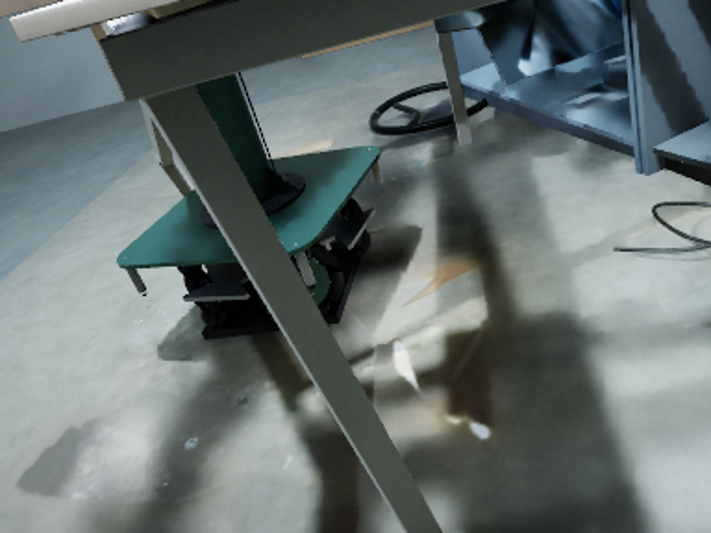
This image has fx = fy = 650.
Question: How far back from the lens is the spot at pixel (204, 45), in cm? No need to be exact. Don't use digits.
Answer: forty-four centimetres

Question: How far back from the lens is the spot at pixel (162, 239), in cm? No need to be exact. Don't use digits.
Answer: one hundred forty-four centimetres

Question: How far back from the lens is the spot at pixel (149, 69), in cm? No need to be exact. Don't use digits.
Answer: forty-five centimetres

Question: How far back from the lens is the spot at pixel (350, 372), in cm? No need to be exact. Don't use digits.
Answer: sixty-nine centimetres

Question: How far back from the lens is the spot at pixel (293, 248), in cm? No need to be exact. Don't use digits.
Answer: one hundred twenty-one centimetres

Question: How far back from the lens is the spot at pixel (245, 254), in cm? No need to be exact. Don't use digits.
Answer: sixty centimetres

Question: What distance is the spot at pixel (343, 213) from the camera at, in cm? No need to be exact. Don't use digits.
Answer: one hundred fifty-four centimetres

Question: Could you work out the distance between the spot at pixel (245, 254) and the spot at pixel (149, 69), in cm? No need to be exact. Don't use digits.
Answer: nineteen centimetres

